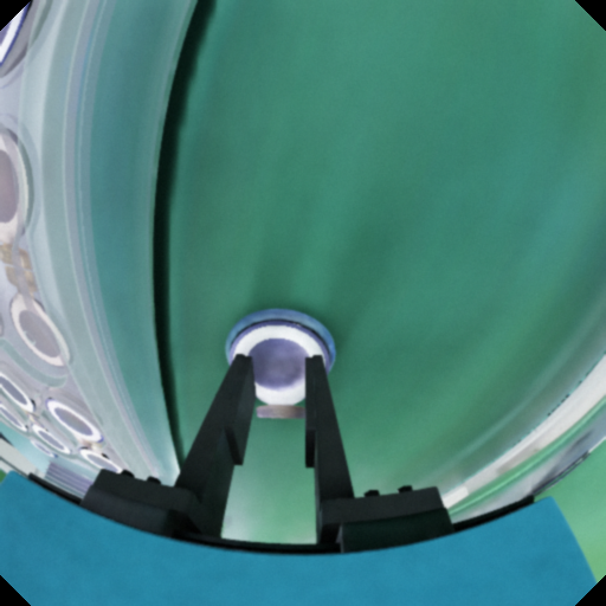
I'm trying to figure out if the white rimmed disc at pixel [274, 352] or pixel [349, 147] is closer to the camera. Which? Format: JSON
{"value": "pixel [349, 147]"}
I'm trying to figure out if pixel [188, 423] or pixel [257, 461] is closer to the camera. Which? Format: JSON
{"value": "pixel [188, 423]"}
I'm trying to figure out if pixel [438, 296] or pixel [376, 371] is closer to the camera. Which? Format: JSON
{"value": "pixel [438, 296]"}
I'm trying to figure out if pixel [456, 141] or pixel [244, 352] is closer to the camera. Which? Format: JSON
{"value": "pixel [456, 141]"}
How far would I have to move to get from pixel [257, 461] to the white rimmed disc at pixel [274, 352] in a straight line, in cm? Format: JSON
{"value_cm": 13.7}
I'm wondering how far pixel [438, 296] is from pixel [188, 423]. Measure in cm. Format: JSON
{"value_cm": 16.9}
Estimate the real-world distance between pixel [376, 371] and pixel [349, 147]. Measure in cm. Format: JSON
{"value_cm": 10.4}
